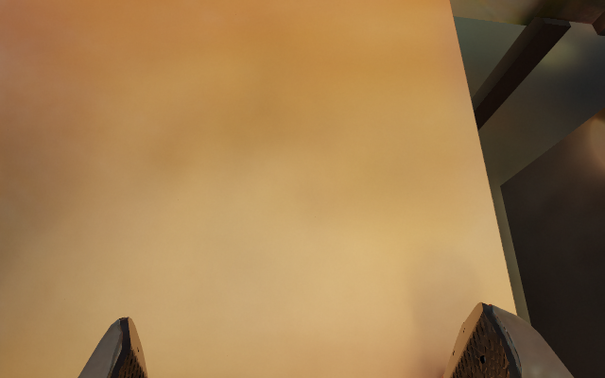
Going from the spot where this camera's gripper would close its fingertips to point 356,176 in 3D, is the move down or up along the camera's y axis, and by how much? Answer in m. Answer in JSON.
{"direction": "up", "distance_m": 0.058}

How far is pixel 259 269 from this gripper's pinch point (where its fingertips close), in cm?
19.1

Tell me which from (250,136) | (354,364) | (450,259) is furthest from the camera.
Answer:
(250,136)

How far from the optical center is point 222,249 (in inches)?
12.08

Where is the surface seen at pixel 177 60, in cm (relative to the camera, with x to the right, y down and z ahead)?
(-18.0, -18.4, 43.2)

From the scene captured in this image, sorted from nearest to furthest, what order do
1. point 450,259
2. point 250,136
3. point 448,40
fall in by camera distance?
point 450,259 → point 250,136 → point 448,40

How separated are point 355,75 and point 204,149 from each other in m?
0.24

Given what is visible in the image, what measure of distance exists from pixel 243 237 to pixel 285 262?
0.05 m

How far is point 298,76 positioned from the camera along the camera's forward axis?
43.2cm

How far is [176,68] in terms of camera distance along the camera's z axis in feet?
1.39

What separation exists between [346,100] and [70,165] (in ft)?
1.14

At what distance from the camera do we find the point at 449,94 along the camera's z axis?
0.43m

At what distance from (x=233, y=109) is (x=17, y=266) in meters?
0.28

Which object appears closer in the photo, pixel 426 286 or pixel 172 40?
pixel 426 286

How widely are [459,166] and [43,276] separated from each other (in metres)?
0.46

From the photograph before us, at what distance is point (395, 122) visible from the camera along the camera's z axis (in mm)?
401

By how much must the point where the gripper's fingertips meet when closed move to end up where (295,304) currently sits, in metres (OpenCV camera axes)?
(-0.005, 0.068, 0.169)

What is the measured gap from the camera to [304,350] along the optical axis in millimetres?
269

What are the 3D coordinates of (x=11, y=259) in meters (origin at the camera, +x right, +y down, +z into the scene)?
(-0.281, 0.068, 0.291)

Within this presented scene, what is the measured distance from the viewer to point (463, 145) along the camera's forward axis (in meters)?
0.39

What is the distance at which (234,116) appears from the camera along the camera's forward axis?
390mm

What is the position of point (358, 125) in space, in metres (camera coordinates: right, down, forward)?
(0.074, -0.084, 0.395)

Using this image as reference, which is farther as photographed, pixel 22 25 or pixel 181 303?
pixel 22 25

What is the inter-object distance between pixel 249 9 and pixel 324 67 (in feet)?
0.58

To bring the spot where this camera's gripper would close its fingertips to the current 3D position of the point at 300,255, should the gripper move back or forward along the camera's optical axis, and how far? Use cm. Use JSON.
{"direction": "forward", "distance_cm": 19.2}

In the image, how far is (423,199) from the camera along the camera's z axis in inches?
13.70

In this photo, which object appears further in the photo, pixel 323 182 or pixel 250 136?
pixel 250 136
